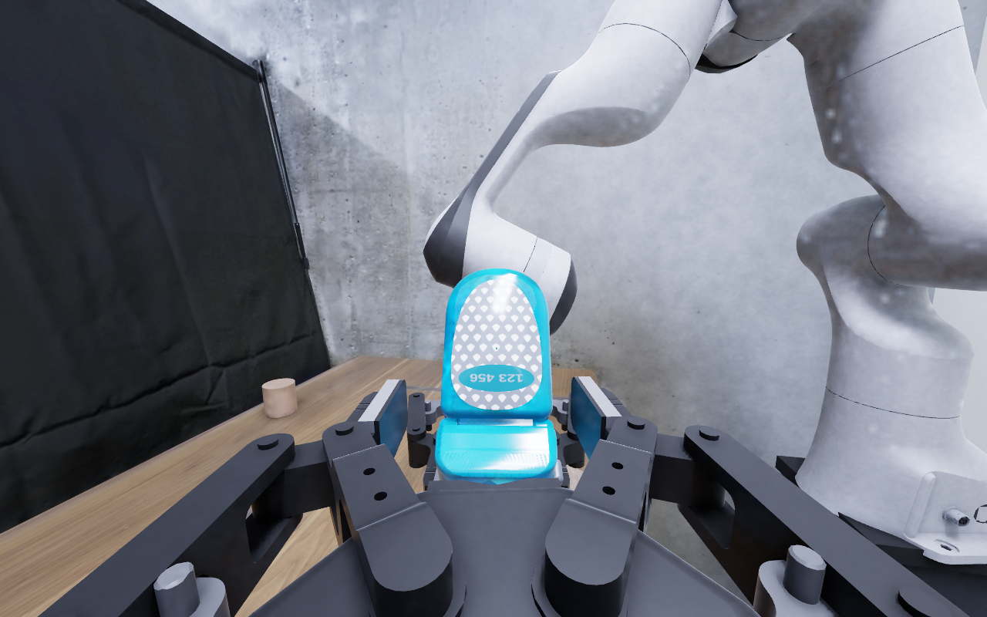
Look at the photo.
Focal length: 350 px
- the point at (601, 139) from gripper fingertips: 34.2 centimeters
- the point at (638, 131) depth along approach from fingertips: 25.5 centimeters
- the point at (281, 581) horizontal side vs hand: left
- forward reach from the jaw tips to the point at (281, 581): 16.2 centimeters
- sideways alignment to the point at (638, 131): 16.2 centimeters to the right
